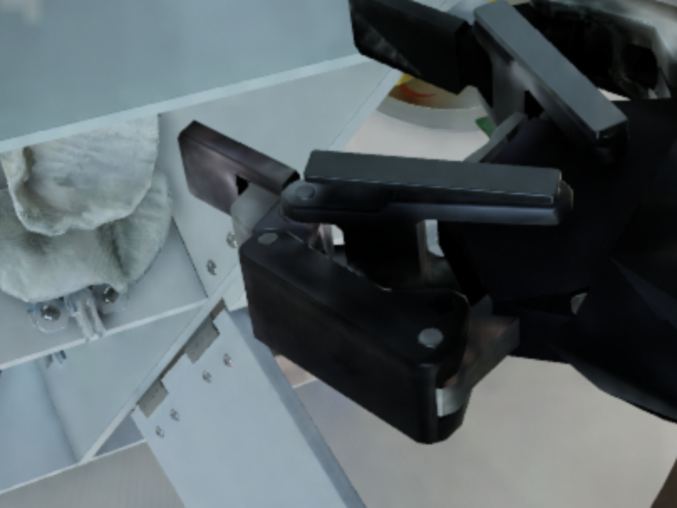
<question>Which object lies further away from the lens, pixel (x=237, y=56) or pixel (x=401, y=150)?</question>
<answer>pixel (x=401, y=150)</answer>
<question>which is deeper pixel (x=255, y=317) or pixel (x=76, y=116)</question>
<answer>pixel (x=76, y=116)</answer>
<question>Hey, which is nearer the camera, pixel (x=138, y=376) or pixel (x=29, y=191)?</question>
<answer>pixel (x=29, y=191)</answer>
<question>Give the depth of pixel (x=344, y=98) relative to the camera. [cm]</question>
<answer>59.0</answer>
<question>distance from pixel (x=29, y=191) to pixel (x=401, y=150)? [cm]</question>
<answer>17.3</answer>
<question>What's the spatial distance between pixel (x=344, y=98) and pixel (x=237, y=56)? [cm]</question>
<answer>8.2</answer>
